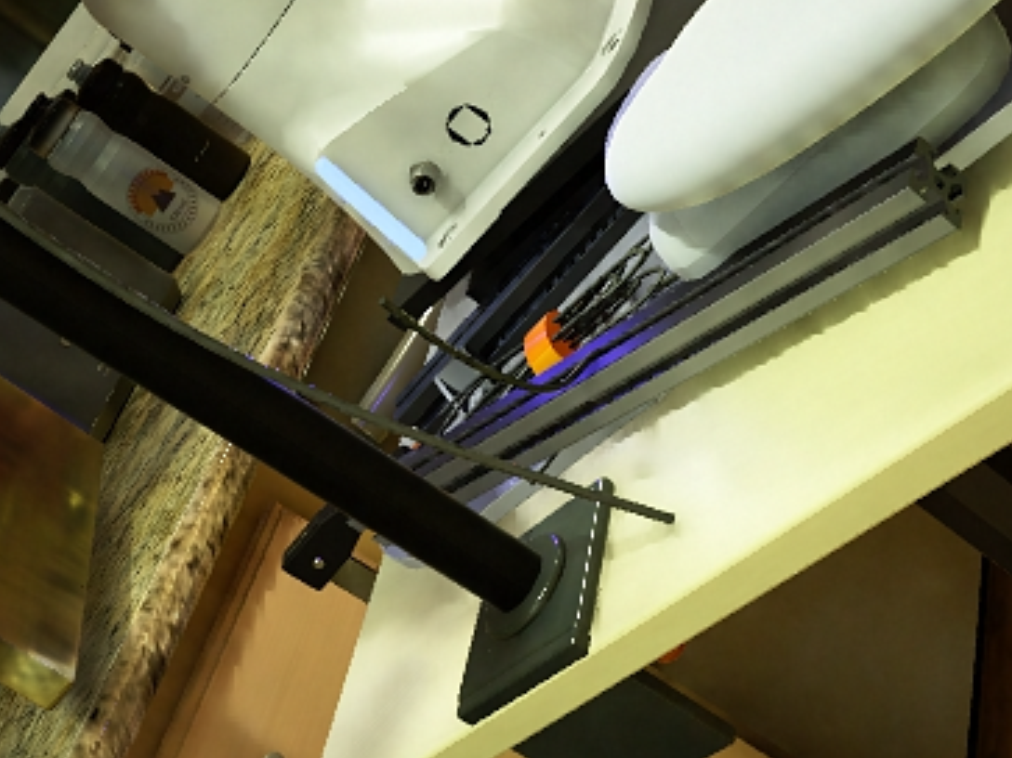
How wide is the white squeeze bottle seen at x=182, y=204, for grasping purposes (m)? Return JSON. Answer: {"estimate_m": 0.08}
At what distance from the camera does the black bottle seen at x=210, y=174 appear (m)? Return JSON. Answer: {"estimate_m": 1.82}
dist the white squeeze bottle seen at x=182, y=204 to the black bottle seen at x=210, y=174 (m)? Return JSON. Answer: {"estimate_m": 0.06}
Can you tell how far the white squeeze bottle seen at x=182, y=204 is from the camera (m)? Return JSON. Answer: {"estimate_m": 1.78}
